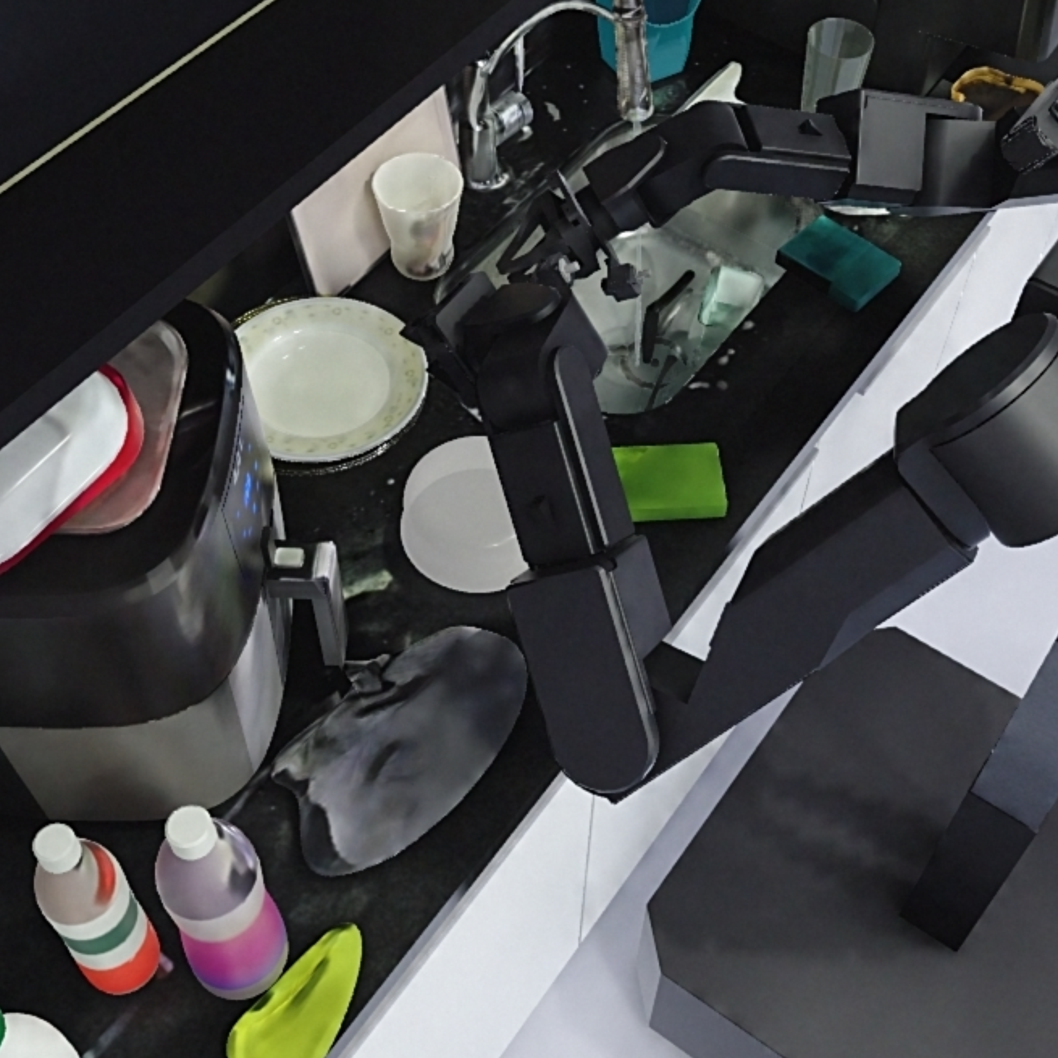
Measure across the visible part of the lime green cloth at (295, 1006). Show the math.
Real span ≈ 6.3 cm
Edge pixels: (274, 985), (332, 1041)
Span in the image = √((332 - 274)² + (1041 - 985)²) = 81 px
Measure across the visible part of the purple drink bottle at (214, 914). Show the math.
Real span ≈ 6.9 cm
Edge pixels: (179, 930), (268, 891)
Span in the image = √((268 - 179)² + (930 - 891)²) = 97 px
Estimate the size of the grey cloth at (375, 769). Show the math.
Real span ≈ 25.3 cm
Edge pixels: (308, 864), (477, 628)
Span in the image = √((477 - 308)² + (864 - 628)²) = 290 px
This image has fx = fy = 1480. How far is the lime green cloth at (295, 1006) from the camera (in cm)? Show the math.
Depth = focal length · real span / span in the image = 1480 · 6.3 / 81 = 115.1 cm
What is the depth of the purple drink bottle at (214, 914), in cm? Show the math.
Depth = focal length · real span / span in the image = 1480 · 6.9 / 97 = 105.3 cm
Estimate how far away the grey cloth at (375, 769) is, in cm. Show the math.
Depth = focal length · real span / span in the image = 1480 · 25.3 / 290 = 129.1 cm
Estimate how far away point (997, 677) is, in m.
2.33
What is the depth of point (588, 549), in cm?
107.1
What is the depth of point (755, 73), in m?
1.86
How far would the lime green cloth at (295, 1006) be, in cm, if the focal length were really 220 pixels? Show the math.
Depth = focal length · real span / span in the image = 220 · 6.3 / 81 = 17.1 cm
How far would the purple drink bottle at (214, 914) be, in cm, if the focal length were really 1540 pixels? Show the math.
Depth = focal length · real span / span in the image = 1540 · 6.9 / 97 = 109.5 cm
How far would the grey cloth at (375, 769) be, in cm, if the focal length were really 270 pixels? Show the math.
Depth = focal length · real span / span in the image = 270 · 25.3 / 290 = 23.6 cm
